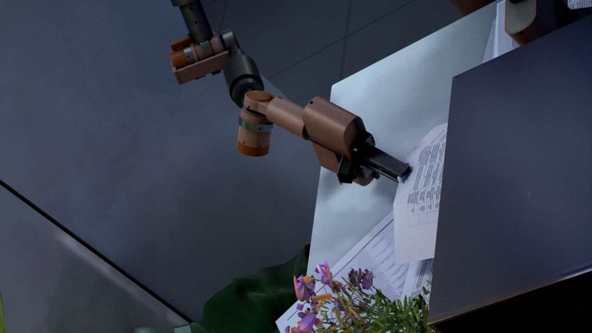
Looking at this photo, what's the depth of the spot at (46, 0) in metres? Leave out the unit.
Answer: 2.42
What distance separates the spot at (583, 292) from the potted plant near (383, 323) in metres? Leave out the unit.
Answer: 0.39
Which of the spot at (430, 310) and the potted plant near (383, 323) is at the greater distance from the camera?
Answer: potted plant near (383, 323)
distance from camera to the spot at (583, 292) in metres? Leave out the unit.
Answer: 1.40
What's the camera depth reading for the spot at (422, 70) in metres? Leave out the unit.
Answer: 2.28
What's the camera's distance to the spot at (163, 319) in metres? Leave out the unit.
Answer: 2.44
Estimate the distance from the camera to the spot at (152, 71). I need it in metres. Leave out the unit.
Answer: 2.57
